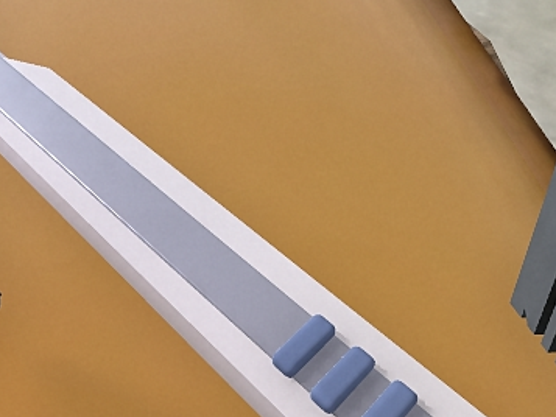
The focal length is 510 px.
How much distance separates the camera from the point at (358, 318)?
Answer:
7.3 centimetres.
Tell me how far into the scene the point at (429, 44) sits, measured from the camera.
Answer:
13.7 centimetres.
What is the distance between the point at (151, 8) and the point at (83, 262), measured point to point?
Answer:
8.1 centimetres.
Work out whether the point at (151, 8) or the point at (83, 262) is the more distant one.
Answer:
The point at (151, 8).
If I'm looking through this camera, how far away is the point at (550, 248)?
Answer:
7.2 centimetres.
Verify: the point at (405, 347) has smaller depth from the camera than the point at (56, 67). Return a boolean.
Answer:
True
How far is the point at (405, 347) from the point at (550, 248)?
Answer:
2.6 centimetres.
